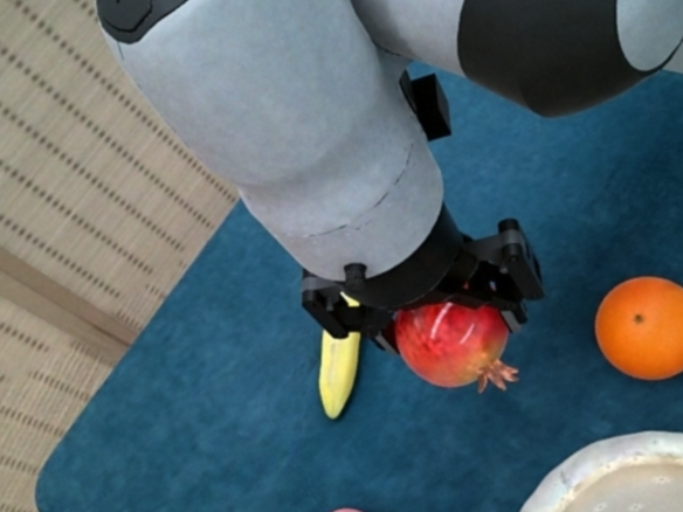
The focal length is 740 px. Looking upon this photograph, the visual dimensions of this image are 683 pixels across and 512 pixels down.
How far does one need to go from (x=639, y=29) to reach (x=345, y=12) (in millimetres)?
103

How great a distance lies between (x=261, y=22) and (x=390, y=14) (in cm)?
6.2

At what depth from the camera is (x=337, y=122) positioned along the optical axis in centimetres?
27.9

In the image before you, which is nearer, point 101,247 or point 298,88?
point 298,88

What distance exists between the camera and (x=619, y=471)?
0.449 metres

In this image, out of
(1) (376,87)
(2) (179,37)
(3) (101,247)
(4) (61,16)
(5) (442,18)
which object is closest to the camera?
(2) (179,37)

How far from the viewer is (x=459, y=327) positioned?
46.6 centimetres

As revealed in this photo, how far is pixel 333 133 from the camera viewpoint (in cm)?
28.1

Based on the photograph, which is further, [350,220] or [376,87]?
[350,220]

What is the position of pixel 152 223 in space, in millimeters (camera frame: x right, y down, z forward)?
(-302, -51, 1183)

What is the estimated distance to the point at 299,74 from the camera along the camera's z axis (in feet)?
0.848

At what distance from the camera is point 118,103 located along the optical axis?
1.063 meters

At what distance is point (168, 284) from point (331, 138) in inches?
40.04

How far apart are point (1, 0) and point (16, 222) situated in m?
0.290

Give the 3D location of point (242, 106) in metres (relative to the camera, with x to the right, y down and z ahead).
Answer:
(-0.034, -0.052, 0.258)

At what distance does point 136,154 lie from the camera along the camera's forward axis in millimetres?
1115

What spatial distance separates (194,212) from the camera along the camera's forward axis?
48.67 inches
